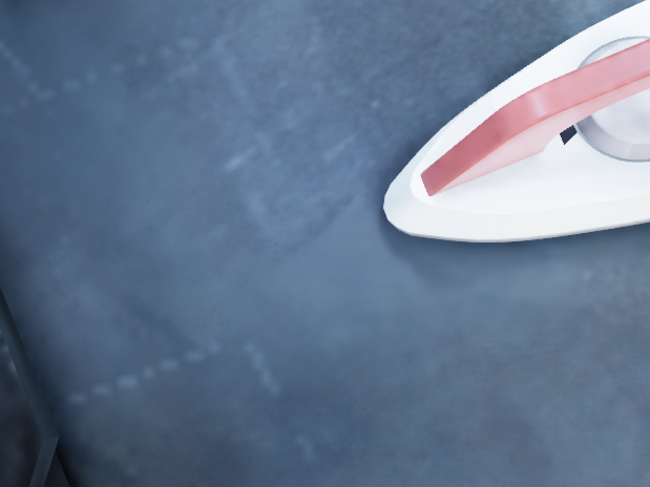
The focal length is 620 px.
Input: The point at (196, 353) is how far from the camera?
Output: 25.9 centimetres
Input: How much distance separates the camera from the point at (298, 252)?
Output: 25.4 centimetres
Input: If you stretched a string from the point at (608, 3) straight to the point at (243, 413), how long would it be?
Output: 21.7 centimetres
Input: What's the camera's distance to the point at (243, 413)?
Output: 25.1 centimetres
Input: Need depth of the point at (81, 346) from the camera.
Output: 27.1 centimetres
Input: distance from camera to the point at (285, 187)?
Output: 25.9 centimetres
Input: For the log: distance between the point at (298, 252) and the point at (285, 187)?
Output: 2.8 centimetres
